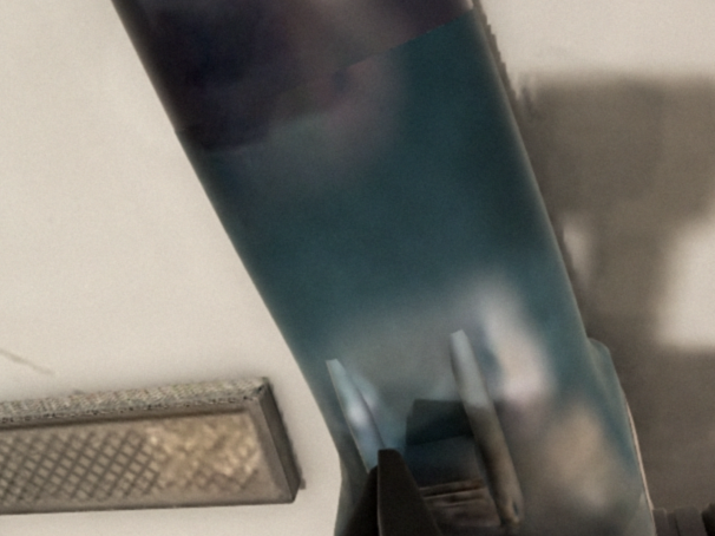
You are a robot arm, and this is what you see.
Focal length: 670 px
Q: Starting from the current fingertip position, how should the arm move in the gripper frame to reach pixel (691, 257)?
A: 3.1 inches to the right, then 0.1 inches up, then 2.9 inches forward.
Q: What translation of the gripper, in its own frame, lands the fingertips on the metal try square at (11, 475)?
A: 4.9 inches to the left, then 3.6 inches down, then 3.7 inches forward.
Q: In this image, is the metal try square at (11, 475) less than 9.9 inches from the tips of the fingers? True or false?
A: True.
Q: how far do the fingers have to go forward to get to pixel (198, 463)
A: About 3.3 inches.
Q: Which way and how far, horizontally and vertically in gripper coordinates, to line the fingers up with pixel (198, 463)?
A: 2.2 inches to the left, then 3.0 inches down.
